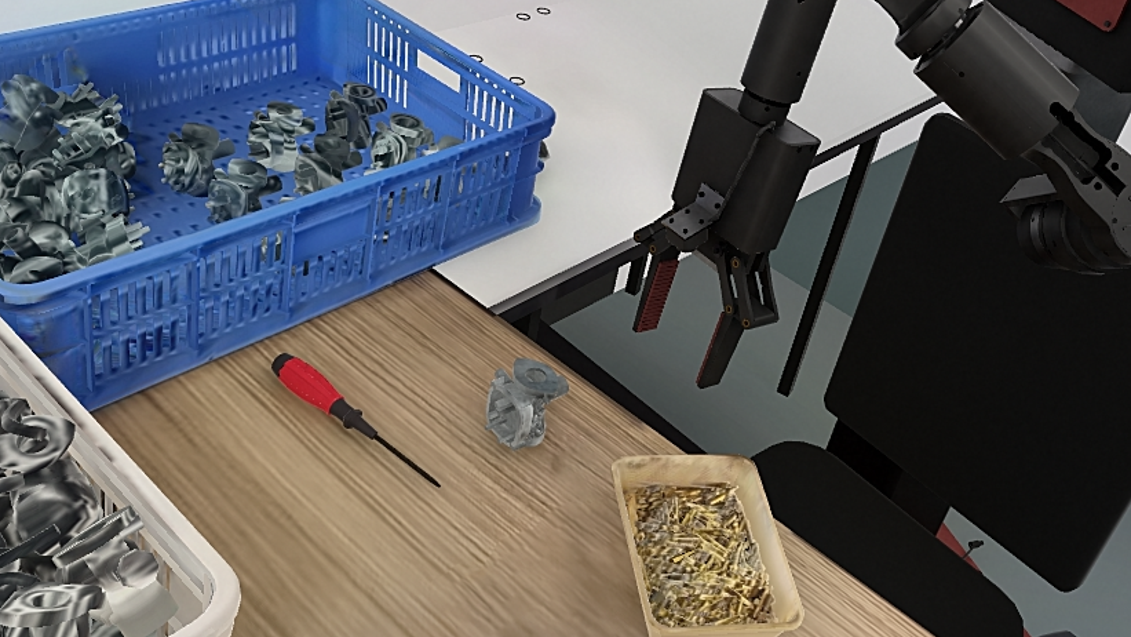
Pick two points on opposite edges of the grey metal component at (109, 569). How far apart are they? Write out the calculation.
Real span ~ 7.4 cm
Edge pixels: (86, 529), (146, 635)
Span in pixels = sqrt((146 - 86)**2 + (635 - 529)**2) = 122 px
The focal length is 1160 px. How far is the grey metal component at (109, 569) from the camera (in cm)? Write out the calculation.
Depth = focal length * real span / span in pixels = 1160 * 7.4 / 122 = 70.4 cm
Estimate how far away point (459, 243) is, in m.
1.223
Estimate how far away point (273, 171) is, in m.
1.289
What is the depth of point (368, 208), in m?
1.094
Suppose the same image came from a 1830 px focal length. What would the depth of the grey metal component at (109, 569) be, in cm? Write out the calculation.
Depth = focal length * real span / span in pixels = 1830 * 7.4 / 122 = 111.0 cm
